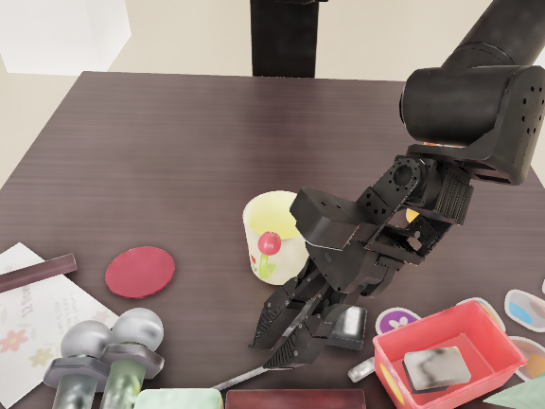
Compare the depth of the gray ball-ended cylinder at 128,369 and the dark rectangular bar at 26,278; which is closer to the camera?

The gray ball-ended cylinder is nearer.

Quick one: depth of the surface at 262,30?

It's about 1101 millimeters away.

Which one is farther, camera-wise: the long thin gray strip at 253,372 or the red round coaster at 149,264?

The red round coaster is farther.

